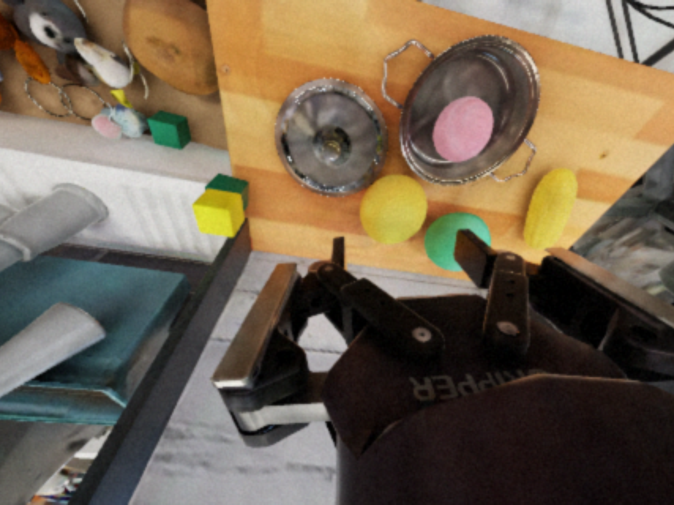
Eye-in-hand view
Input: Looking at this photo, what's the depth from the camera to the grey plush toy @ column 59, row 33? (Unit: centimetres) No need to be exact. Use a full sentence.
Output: The grey plush toy @ column 59, row 33 has a depth from the camera of 24 centimetres.
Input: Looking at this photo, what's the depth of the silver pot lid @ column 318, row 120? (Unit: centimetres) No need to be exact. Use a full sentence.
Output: The silver pot lid @ column 318, row 120 has a depth from the camera of 21 centimetres.
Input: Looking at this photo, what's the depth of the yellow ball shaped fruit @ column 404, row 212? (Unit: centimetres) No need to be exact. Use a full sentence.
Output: The yellow ball shaped fruit @ column 404, row 212 has a depth from the camera of 20 centimetres.
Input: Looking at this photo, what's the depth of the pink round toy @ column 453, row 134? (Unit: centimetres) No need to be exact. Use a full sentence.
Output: The pink round toy @ column 453, row 134 has a depth from the camera of 16 centimetres.
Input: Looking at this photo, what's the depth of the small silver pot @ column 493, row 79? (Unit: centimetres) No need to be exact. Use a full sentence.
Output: The small silver pot @ column 493, row 79 has a depth from the camera of 18 centimetres.
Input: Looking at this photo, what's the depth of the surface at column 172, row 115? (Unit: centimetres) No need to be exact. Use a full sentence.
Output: The surface at column 172, row 115 has a depth from the camera of 31 centimetres.
